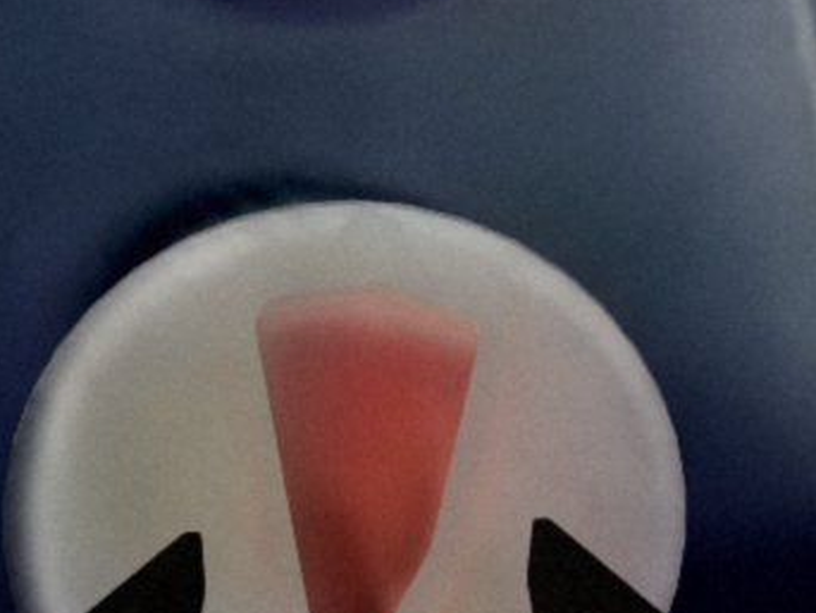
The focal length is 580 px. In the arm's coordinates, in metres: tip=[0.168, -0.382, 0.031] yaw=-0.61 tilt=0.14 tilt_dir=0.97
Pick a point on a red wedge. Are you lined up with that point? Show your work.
Red wedge: at (328, 354)
Spot straight below the gripper: (370, 476)
Offset right in the image ≈ -0.010 m
Offset up in the image ≈ 0.028 m
Image right, in the arm's axes = (cos(yaw), sin(yaw)) = (cos(-0.61), sin(-0.61)) = (0.820, -0.573)
Image up, in the arm's axes = (-sin(yaw), cos(yaw)) = (0.573, 0.820)
Move = offset right · image right + offset up · image up = -0.010 · (0.820, -0.573) + 0.028 · (0.573, 0.820) = (0.008, 0.029) m
Target = tip + move = (0.168, -0.382) + (0.008, 0.029) = (0.176, -0.353) m
Length of the move = √(0.008² + 0.029²) = 0.030 m
Lined up (within 0.02 m)? 0.030 ≥ 0.02, so no
